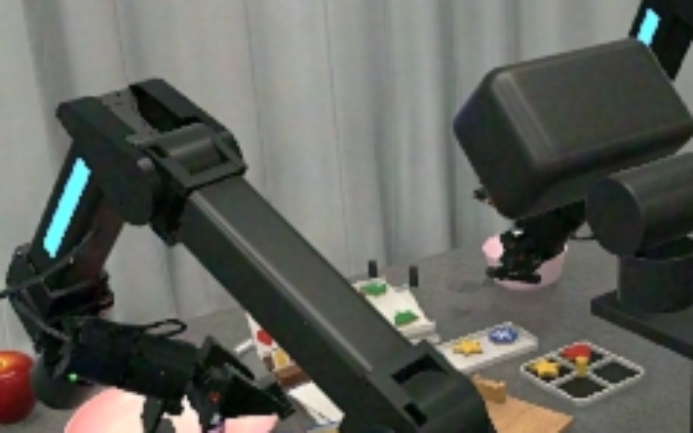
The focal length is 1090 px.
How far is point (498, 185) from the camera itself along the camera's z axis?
2.800ft

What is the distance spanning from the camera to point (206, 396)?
3.203ft

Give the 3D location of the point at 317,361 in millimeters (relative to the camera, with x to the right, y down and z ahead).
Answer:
(-19, 95, 715)

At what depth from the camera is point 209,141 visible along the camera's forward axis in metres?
0.80

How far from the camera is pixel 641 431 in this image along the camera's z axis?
3.814 feet

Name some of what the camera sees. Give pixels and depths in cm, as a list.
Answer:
- tray (571, 387): 125.7 cm
- red apple (10, 373): 126.8 cm

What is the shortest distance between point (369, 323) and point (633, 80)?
32.3 centimetres

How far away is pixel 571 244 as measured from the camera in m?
1.68

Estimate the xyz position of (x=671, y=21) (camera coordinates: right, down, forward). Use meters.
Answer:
(0.324, -0.194, 1.071)

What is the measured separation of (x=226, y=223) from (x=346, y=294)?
96 millimetres

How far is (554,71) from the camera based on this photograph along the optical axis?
85.0cm

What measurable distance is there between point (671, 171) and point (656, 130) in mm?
62

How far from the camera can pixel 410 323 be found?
4.492ft

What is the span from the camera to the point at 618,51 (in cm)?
88.6
